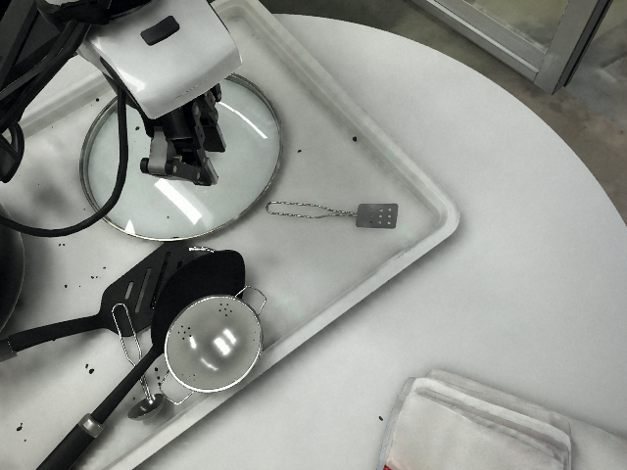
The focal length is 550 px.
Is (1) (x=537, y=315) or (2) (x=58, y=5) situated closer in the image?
(2) (x=58, y=5)

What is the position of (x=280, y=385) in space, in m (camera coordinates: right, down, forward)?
(-0.033, 0.150, 0.547)

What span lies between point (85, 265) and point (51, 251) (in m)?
0.05

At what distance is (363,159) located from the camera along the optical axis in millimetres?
643

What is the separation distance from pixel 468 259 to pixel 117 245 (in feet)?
1.28

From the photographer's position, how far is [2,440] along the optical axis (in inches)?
21.28

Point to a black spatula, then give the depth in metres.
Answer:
(111,295), 0.595 metres

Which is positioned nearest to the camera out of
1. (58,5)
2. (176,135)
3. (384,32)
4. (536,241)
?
(58,5)

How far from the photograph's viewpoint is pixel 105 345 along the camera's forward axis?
0.57 metres

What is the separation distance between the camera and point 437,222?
1.956 ft

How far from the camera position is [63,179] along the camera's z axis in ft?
2.19

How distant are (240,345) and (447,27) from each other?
4.656 ft

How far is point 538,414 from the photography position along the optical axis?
1.604ft

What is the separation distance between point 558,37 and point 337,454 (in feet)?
4.17

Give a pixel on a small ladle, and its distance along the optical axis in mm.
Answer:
(152, 404), 543 mm

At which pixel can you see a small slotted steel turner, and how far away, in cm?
(361, 222), 60.5 cm

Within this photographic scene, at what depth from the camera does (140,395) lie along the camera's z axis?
0.55 meters

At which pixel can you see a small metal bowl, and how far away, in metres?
(233, 347), 0.555 metres

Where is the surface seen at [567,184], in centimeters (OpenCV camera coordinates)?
(28.5, -5.7, 61.7)

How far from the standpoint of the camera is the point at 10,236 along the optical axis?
1.876 ft

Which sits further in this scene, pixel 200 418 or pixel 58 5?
pixel 200 418

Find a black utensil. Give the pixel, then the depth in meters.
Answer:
(169, 301), 0.567 meters
